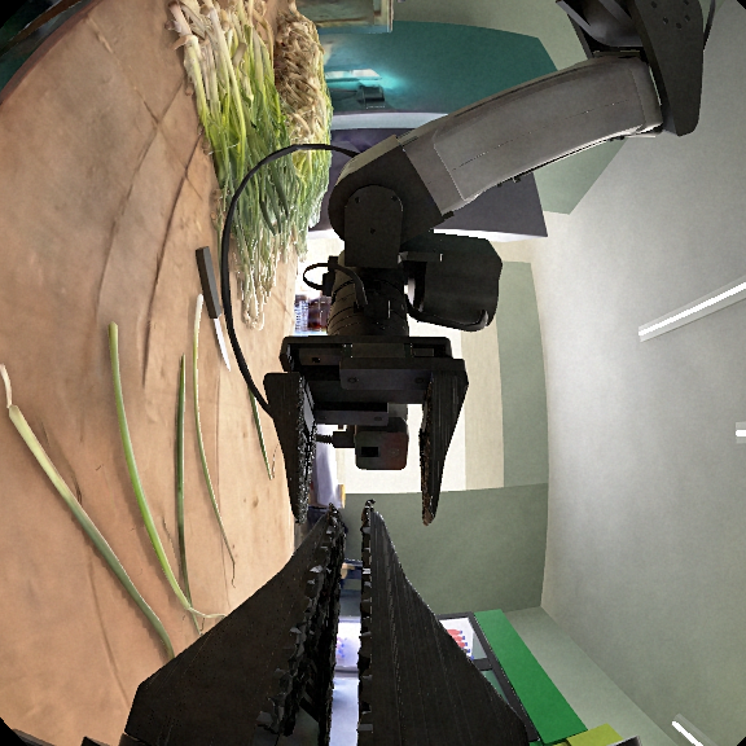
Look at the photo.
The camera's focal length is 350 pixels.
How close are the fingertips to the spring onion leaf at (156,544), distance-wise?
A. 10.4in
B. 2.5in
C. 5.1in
A
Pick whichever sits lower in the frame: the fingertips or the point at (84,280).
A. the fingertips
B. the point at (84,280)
A
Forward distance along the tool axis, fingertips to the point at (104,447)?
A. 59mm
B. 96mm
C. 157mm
B
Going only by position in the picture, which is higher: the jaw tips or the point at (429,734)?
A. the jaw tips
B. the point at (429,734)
A
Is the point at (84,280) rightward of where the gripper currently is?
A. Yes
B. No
B
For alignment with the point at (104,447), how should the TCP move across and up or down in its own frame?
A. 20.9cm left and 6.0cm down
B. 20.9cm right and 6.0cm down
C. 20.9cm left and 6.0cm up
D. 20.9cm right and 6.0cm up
A
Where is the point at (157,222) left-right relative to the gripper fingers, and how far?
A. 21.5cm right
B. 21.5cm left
B
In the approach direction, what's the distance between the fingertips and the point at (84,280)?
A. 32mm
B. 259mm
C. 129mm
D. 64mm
C
